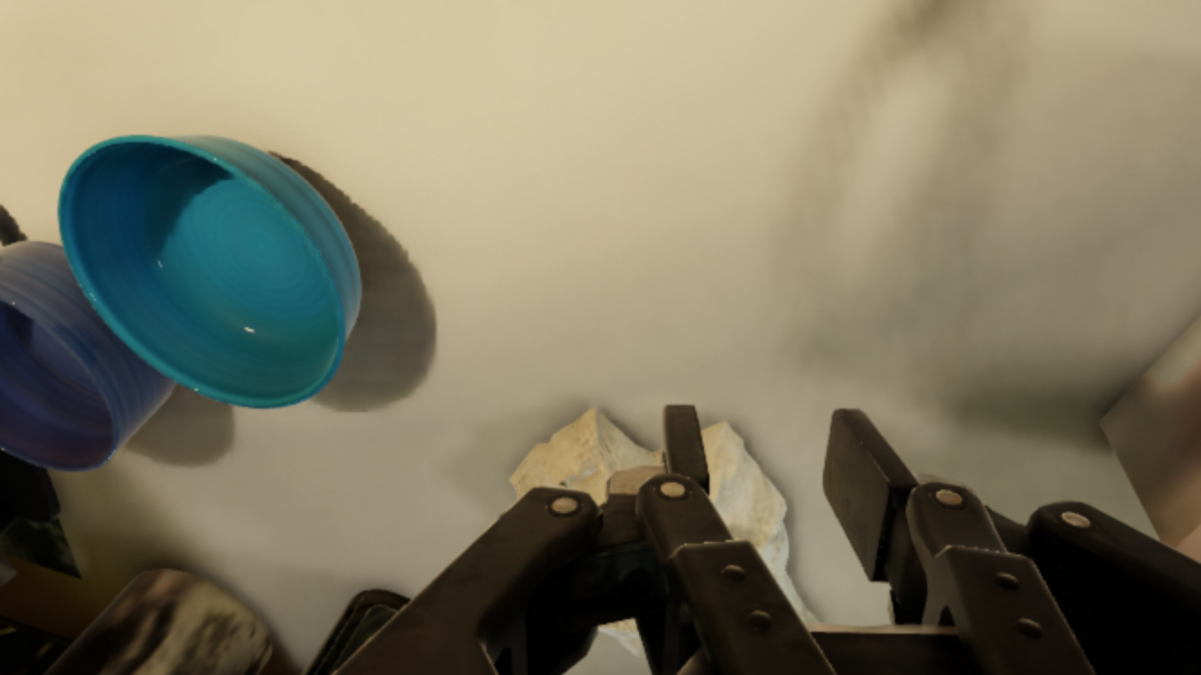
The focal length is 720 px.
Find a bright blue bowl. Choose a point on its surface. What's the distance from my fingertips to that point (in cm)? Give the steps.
Where the fingertips would meet: at (756, 442), depth ≈ 17.1 cm
Bright blue bowl: at (251, 333), depth ≈ 33.3 cm
Ahead = object depth - fingertip depth = 33.3 - 17.1 = 16.2 cm
Right of the fingertips ≈ -20.2 cm
Down from the fingertips ≈ -3.2 cm
Straight-line distance = √(ahead² + right² + down²) = √(16.2² + (-20.2)² + (-3.2)²) = 26.1 cm
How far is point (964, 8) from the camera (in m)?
0.213
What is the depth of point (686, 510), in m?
0.117
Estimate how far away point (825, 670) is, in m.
0.079
